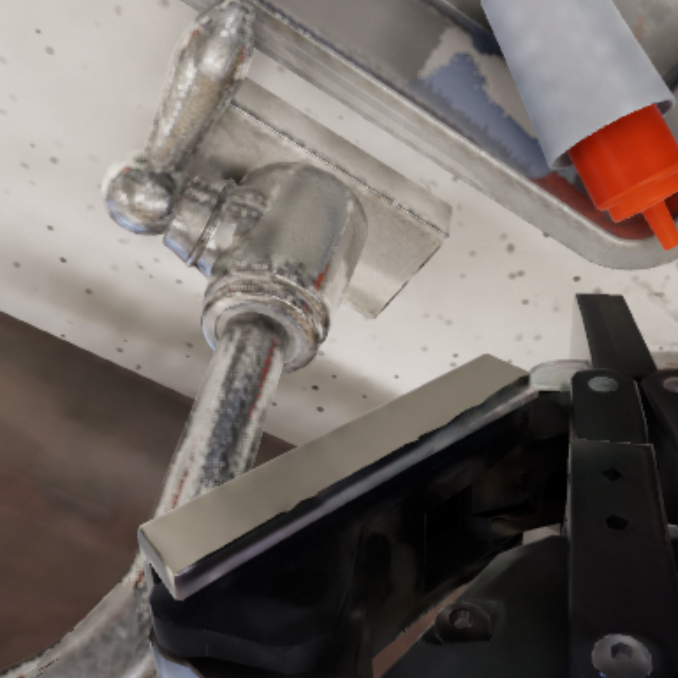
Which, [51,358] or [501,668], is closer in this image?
[501,668]

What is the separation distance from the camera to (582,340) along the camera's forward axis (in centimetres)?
14.6

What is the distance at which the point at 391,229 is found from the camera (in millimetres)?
273

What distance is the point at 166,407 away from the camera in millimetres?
373

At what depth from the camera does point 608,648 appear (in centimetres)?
6.9

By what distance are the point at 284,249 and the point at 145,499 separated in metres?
0.155

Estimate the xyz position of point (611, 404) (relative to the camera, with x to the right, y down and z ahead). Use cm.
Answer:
(4.0, 1.0, 11.4)

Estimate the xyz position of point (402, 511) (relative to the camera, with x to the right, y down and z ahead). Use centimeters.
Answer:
(0.8, 2.2, 10.2)

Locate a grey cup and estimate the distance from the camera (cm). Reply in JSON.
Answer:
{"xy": [590, 81], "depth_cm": 24.4}

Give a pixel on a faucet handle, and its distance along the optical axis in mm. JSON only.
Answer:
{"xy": [140, 189], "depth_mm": 237}

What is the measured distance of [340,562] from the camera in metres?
0.093

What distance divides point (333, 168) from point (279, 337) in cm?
6.5

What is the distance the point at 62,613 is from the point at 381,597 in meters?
0.232

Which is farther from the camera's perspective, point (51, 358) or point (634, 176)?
point (51, 358)

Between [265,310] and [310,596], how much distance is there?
145 millimetres

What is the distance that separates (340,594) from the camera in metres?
0.089

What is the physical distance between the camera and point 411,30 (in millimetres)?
277

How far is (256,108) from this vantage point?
255 millimetres
